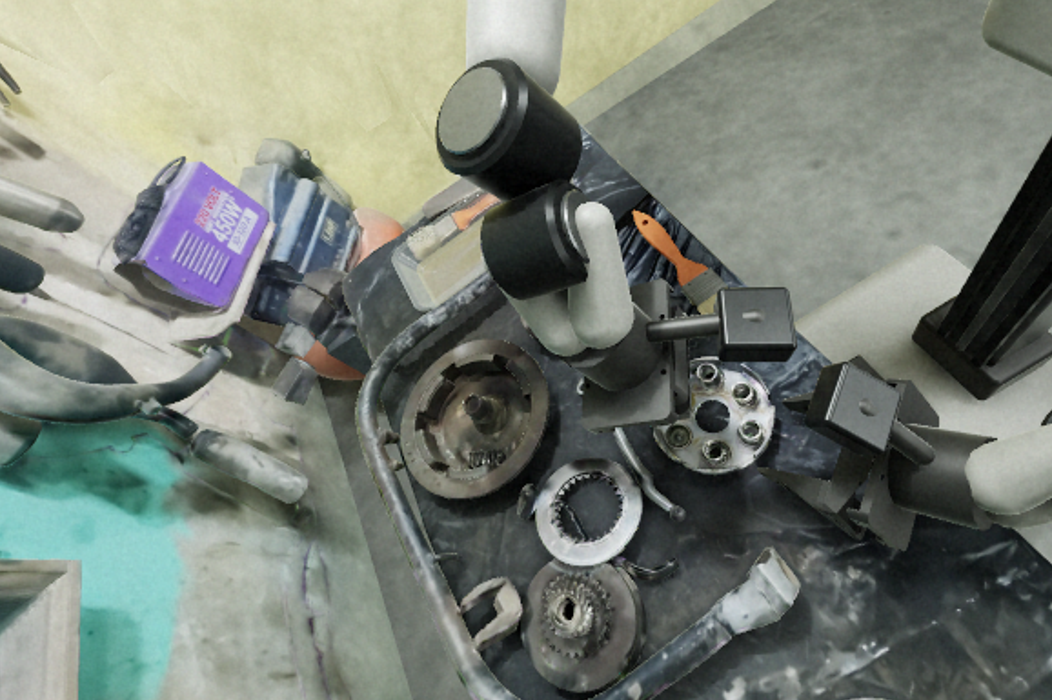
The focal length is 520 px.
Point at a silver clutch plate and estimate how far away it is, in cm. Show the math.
Pixel: (696, 459)
Opposite edges: (689, 468), (751, 367)
Apparent size = sqrt((751 - 689)**2 + (468 - 367)**2) = 119 px
Actual size ~ 10.6 cm
Distance = focal length * actual size / apparent size = 520 * 10.6 / 119 = 46.3 cm
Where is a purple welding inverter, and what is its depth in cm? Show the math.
Pixel: (192, 244)
Opposite edges: (156, 301), (230, 182)
Apparent size = sqrt((230 - 156)**2 + (301 - 182)**2) = 140 px
Actual size ~ 30.9 cm
Distance = focal length * actual size / apparent size = 520 * 30.9 / 140 = 114.8 cm
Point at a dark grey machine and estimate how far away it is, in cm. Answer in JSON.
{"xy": [326, 315], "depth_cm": 114.4}
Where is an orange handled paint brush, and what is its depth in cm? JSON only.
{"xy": [690, 280], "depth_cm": 53.3}
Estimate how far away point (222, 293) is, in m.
1.139
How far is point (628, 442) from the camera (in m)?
0.482
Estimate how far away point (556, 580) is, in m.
0.434
